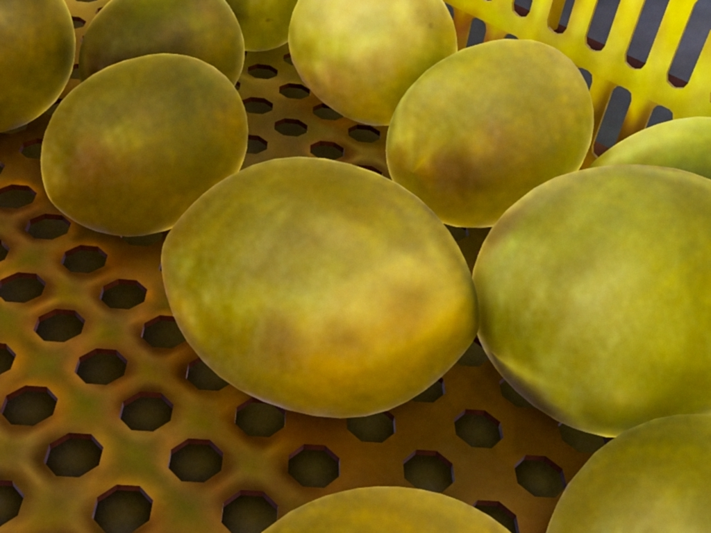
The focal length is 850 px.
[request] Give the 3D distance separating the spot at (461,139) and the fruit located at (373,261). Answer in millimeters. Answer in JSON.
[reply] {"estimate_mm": 78}
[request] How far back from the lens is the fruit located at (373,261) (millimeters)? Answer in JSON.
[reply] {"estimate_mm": 172}
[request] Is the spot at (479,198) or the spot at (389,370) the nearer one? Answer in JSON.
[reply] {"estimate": "spot at (389,370)"}
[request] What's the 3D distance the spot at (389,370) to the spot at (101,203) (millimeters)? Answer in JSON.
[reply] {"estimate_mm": 96}
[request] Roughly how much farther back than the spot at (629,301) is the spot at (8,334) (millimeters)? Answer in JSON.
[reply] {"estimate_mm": 43}
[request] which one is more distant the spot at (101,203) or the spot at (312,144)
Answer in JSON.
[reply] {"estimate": "spot at (312,144)"}
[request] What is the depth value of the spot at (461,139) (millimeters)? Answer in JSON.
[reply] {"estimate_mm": 237}
